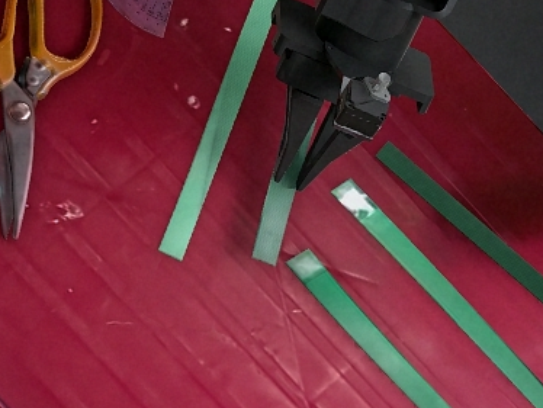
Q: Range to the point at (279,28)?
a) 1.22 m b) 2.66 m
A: b)
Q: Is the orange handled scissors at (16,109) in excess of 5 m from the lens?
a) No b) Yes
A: a)
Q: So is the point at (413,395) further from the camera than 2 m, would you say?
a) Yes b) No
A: a)
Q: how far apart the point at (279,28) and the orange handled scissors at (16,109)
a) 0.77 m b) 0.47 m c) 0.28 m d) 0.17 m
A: d)
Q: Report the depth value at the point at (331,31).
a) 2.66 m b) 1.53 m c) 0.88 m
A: a)
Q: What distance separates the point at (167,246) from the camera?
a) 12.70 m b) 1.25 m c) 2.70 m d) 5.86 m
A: c)
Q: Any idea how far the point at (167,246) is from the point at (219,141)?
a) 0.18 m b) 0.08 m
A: b)
